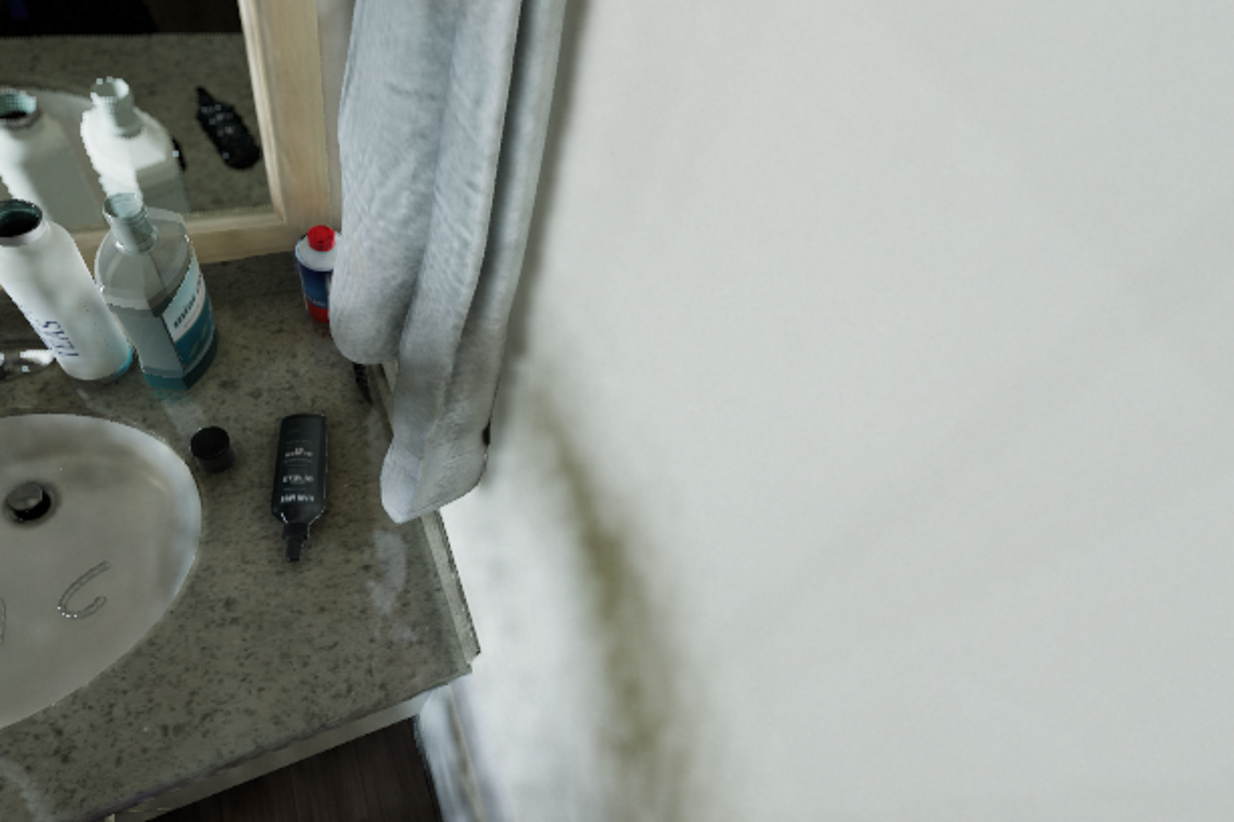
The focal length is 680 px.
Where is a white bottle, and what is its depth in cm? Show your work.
Location: (15, 254)
Opposite edges: (22, 312), (86, 269)
Size in the image = √((86 − 22)² + (312 − 269)²) = 77 px
Physical size ≈ 7.6 cm
Depth = focal length × physical size ÷ size in the image = 680 × 7.6 ÷ 77 = 67.1 cm
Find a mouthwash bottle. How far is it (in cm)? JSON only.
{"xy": [173, 298], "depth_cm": 72.4}
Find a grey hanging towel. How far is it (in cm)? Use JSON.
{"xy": [406, 290], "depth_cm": 39.4}
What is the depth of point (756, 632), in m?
0.240
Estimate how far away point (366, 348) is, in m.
0.426
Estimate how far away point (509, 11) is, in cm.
25.5
